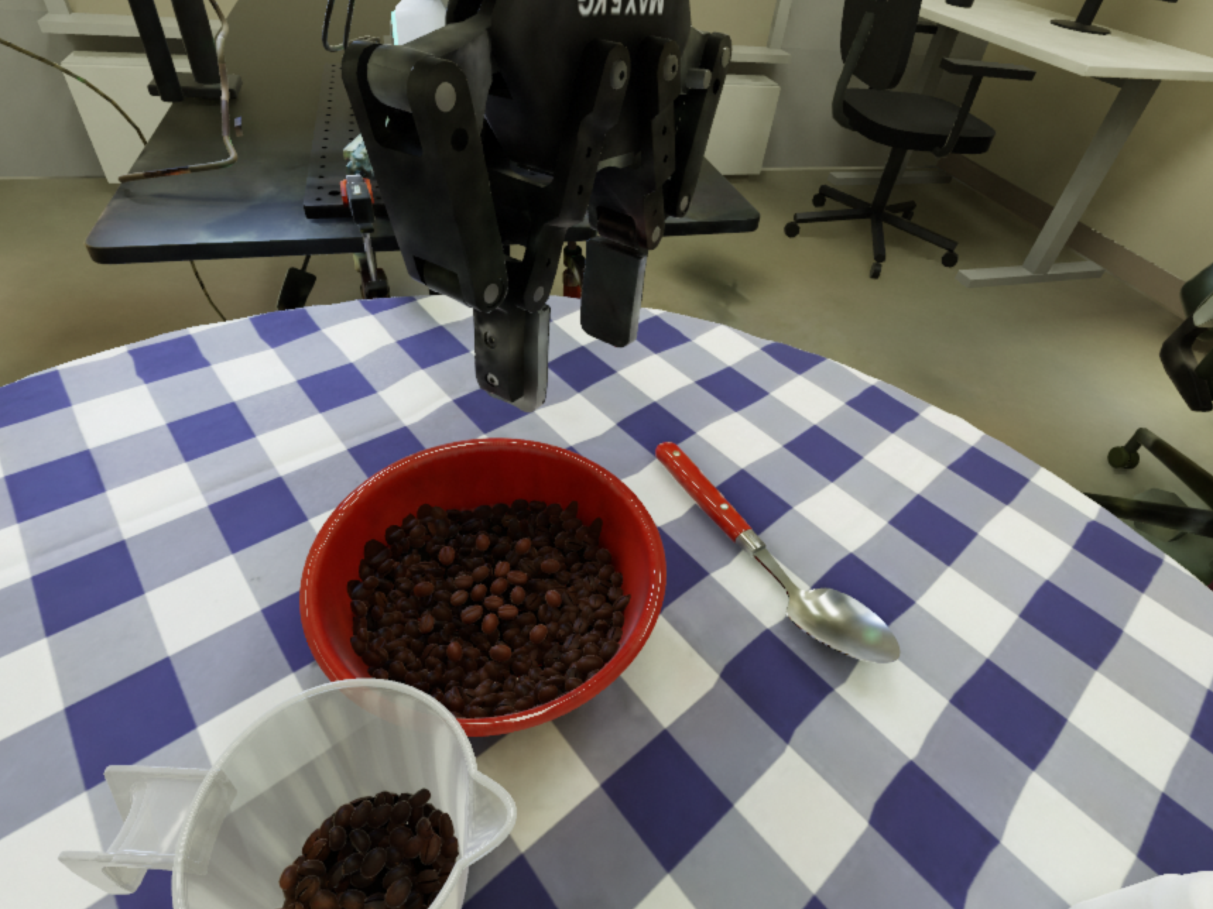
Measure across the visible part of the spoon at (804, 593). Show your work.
Physical size ≈ 14.7 cm
Edges: (686, 492), (886, 663)
Apparent size = √((886 − 686)² + (663 − 492)²) = 263 px
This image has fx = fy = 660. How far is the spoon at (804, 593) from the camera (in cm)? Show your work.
Depth = focal length × physical size / apparent size = 660 × 14.7 / 263 = 36.9 cm
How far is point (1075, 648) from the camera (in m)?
0.36
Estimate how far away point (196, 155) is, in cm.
66.5
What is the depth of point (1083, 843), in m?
0.29
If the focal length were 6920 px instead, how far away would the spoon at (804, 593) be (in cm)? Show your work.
Depth = focal length × physical size / apparent size = 6920 × 14.7 / 263 = 386.8 cm
